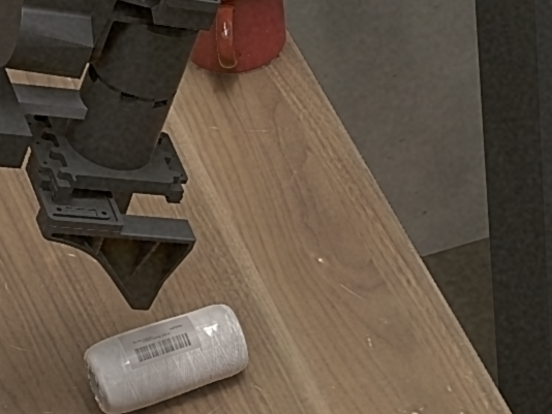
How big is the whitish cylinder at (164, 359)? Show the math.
Physical span ≈ 10.9 cm
Edge pixels: (90, 384), (242, 333)
Apparent span = √((242 − 90)² + (384 − 333)²) = 160 px
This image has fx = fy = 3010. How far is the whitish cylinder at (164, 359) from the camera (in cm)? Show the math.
Distance from the camera = focal length × physical span / apparent span = 3010 × 10.9 / 160 = 205.1 cm
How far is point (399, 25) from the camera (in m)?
3.167
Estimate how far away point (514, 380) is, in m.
2.892
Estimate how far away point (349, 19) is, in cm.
314.1
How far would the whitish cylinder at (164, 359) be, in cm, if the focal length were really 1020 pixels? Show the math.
Distance from the camera = focal length × physical span / apparent span = 1020 × 10.9 / 160 = 69.5 cm
